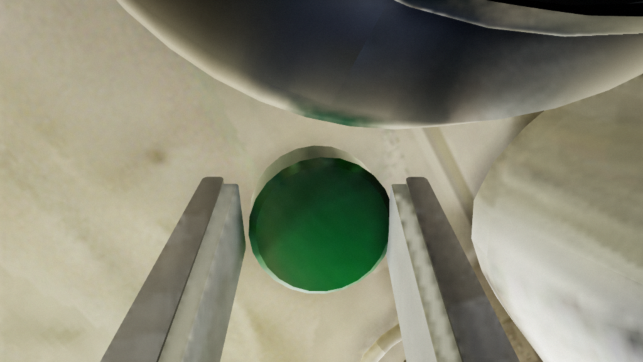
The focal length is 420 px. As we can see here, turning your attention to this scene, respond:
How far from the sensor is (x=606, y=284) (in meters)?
0.095

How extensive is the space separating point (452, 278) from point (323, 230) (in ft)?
0.103

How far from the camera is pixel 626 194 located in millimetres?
96

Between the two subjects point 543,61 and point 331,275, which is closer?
point 543,61

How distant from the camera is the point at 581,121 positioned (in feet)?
0.370

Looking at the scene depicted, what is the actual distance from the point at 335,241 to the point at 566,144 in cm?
6.9

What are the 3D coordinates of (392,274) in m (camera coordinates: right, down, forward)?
(0.014, 0.019, 0.086)

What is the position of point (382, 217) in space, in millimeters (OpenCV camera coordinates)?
(13, 8, 89)

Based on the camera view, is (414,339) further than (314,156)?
No

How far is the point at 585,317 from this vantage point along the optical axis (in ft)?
0.334

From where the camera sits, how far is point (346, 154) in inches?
3.71

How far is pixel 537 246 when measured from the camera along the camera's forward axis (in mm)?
109

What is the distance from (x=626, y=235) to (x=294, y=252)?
73 mm

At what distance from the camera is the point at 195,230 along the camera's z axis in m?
0.073

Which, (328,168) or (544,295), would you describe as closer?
(328,168)

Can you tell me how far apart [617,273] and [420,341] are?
60mm

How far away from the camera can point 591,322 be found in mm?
101

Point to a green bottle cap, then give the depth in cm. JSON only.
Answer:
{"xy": [345, 232], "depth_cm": 8.9}
